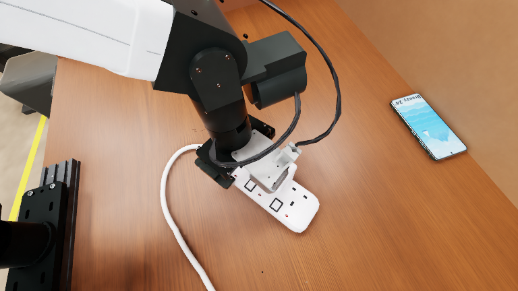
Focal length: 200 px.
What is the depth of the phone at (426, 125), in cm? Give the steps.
Physical size ~ 14.6 cm
Endpoints: (403, 96), (451, 156)
Apparent size = sqrt((451 - 403)**2 + (156 - 96)**2) = 77 px
Distance from the camera = focal length * physical size / apparent size = 200 * 14.6 / 77 = 37.9 cm
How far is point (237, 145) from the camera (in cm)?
26.3
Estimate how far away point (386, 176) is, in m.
0.370
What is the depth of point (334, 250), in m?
0.325
